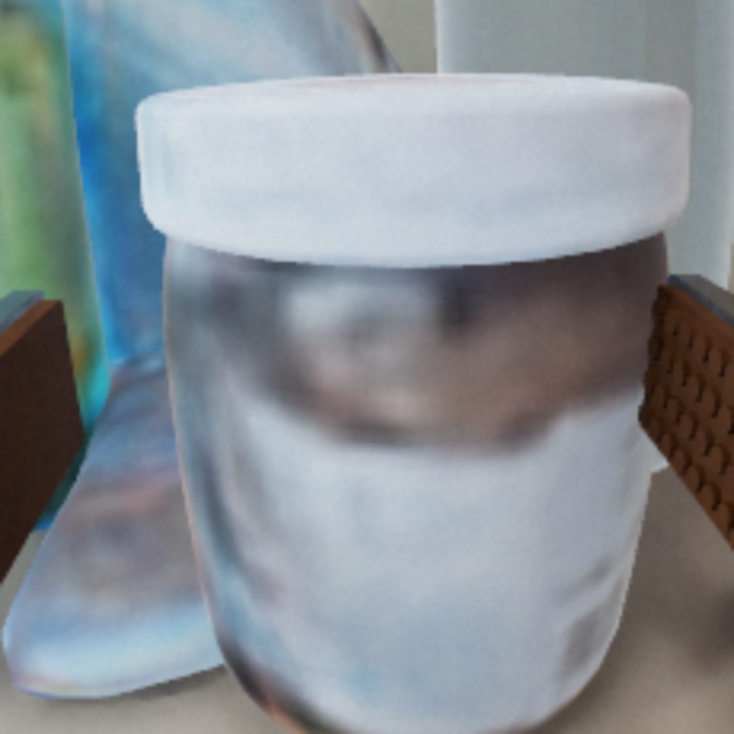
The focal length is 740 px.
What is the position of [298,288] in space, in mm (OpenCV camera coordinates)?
(-8, -9, 82)

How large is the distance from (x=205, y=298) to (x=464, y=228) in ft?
0.12

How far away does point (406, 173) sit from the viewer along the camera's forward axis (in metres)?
0.07

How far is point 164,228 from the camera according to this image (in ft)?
0.29

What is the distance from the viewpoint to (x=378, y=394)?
82 mm

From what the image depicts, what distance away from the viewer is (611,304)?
85 millimetres

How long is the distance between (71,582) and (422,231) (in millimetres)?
99

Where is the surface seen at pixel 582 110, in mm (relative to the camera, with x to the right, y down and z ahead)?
(23, -26, 71)

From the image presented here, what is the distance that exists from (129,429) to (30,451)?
9.6 centimetres

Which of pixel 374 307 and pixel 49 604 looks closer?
pixel 374 307

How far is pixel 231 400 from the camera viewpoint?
0.298 feet

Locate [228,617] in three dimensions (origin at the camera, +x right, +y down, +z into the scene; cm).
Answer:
(-2.2, 4.1, 11.3)

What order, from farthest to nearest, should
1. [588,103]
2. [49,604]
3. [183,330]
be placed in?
[49,604]
[183,330]
[588,103]

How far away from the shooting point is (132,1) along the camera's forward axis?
6.83 inches

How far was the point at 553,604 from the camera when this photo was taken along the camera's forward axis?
99 millimetres

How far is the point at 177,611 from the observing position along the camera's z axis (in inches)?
5.15

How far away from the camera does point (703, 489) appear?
75 mm

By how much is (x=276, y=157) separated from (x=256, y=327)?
2.1cm

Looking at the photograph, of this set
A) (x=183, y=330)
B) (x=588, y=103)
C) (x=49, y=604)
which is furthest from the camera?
(x=49, y=604)

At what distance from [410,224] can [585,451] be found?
3.8cm

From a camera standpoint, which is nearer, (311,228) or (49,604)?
(311,228)

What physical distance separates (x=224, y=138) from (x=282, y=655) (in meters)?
0.07
